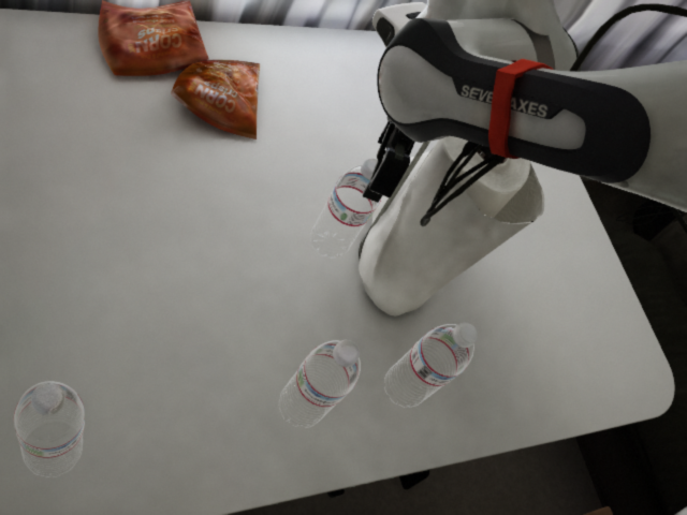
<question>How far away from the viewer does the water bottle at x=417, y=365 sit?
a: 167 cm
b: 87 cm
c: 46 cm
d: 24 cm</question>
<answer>b</answer>
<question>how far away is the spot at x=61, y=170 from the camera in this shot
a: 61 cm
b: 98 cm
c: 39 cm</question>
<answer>b</answer>
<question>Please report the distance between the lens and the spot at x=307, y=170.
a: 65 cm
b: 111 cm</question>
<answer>b</answer>
